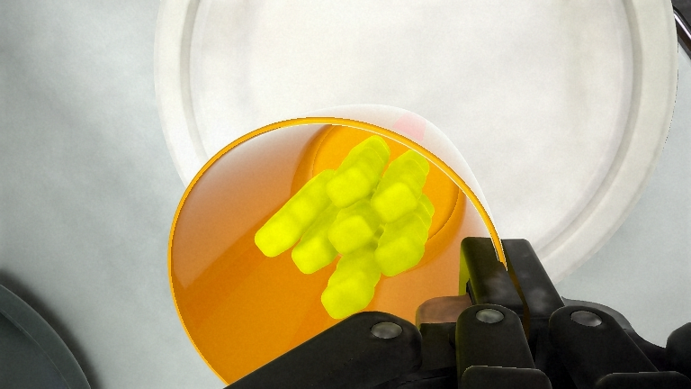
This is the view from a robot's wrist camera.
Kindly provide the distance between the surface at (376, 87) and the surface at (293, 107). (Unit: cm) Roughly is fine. about 3 cm
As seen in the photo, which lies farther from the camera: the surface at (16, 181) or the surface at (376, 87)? the surface at (16, 181)
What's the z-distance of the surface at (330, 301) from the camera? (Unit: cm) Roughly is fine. about 18 cm
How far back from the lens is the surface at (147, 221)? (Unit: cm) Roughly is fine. about 41 cm
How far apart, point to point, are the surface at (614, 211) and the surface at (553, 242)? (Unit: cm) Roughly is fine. about 2 cm
